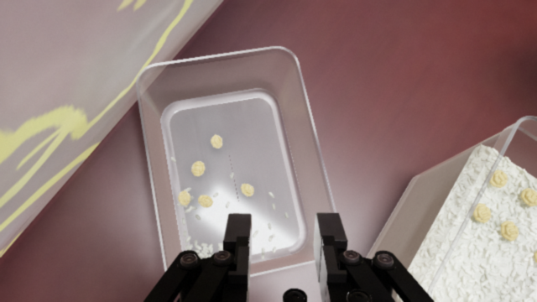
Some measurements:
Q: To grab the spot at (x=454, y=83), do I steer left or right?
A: right
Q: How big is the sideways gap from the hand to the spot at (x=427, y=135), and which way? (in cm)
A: 11.7 to the right
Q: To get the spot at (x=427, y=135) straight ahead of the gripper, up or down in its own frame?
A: down
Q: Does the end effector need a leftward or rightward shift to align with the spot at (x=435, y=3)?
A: right
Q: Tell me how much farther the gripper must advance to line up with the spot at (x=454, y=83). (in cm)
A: 21.5
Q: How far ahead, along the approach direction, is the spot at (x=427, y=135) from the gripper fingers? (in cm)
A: 18.5
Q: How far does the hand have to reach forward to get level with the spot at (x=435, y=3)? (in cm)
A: 26.0
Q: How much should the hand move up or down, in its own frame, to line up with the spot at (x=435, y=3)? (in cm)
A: 5.1 up
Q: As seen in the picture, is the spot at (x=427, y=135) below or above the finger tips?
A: above
